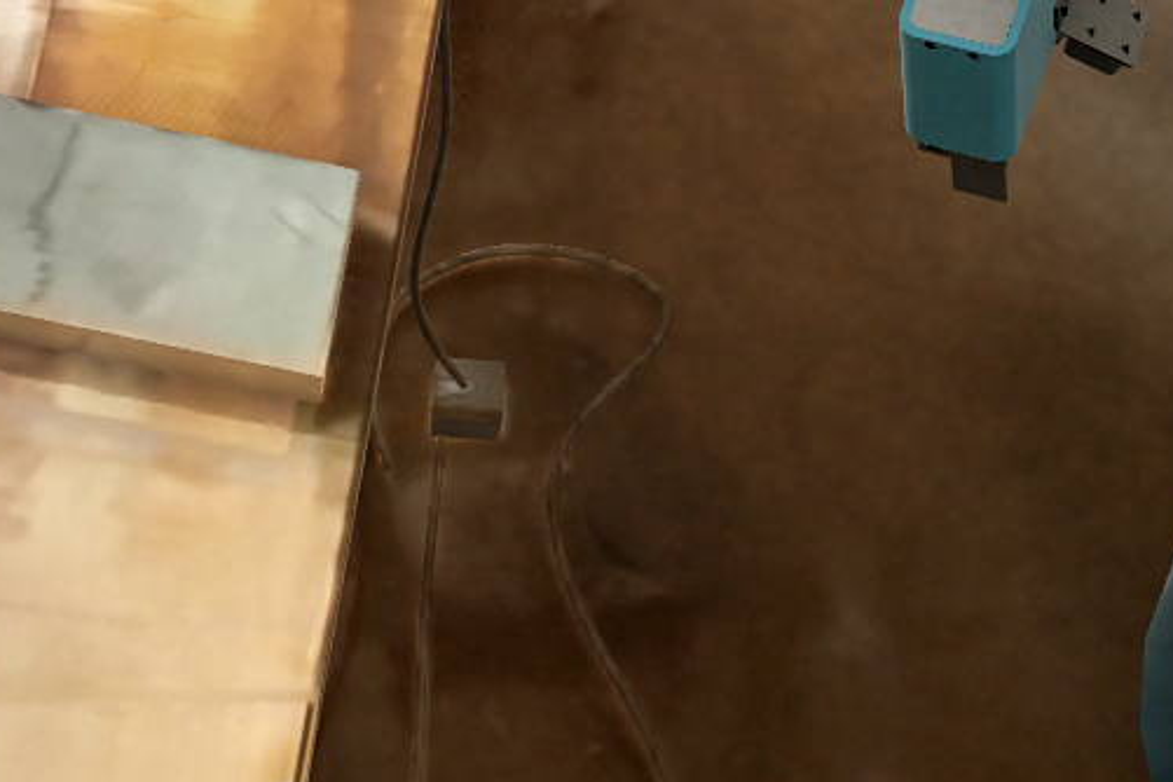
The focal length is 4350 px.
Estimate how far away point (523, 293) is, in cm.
322.0
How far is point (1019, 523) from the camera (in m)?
3.174
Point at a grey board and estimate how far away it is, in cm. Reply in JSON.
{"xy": [122, 228], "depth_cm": 203.1}
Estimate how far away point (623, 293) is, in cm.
322.9
